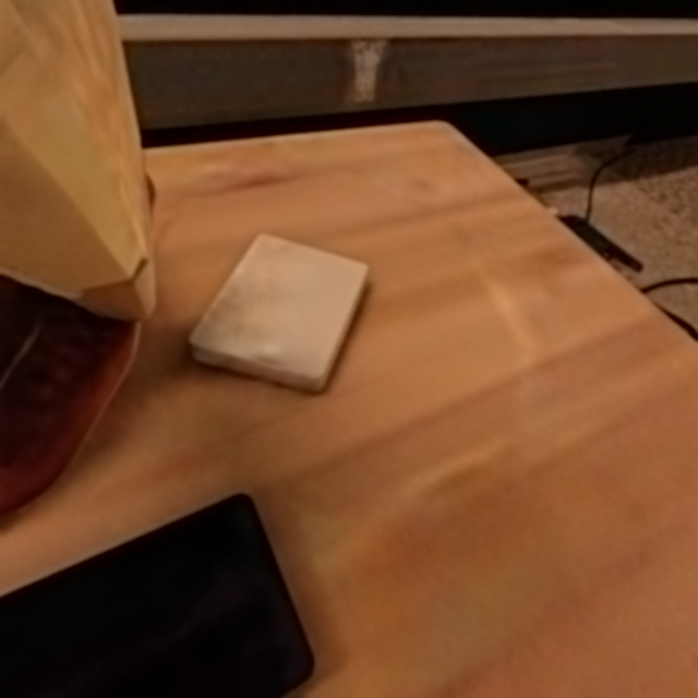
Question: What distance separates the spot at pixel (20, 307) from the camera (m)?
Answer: 0.099 m

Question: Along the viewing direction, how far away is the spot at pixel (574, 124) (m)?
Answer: 1.307 m

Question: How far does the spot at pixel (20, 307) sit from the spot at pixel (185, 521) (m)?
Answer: 0.090 m

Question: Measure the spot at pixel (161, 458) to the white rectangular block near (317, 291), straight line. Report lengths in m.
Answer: 0.120 m

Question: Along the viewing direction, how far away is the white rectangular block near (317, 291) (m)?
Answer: 0.230 m

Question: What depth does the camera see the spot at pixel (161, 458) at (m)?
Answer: 0.181 m

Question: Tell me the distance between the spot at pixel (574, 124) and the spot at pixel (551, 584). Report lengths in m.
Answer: 1.576 m

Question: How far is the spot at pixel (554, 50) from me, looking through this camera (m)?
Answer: 0.819 m

